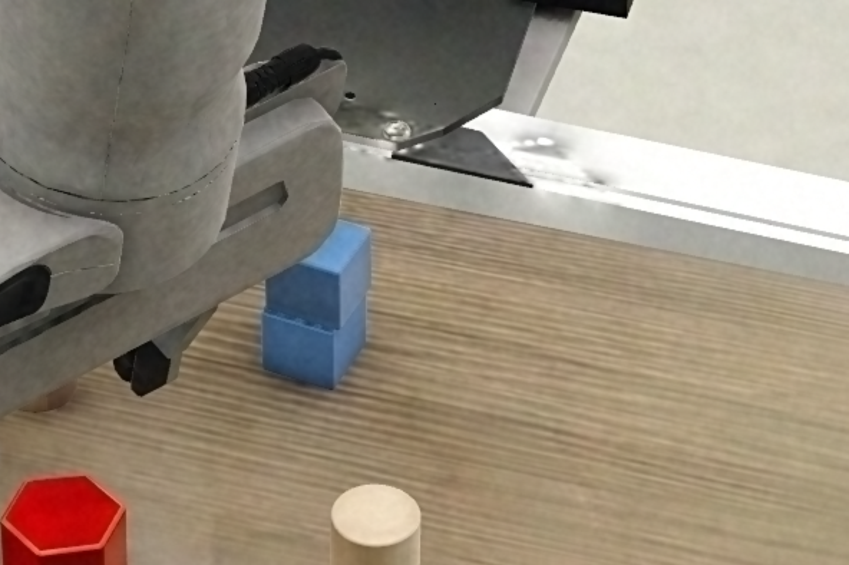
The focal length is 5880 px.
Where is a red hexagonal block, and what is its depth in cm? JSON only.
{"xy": [86, 557], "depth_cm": 197.6}
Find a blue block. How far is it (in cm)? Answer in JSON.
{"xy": [323, 356], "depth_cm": 207.9}
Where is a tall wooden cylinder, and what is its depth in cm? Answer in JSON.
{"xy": [366, 514], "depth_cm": 191.1}
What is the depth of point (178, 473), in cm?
205.8
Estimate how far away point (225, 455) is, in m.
2.065
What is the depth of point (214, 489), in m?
2.052
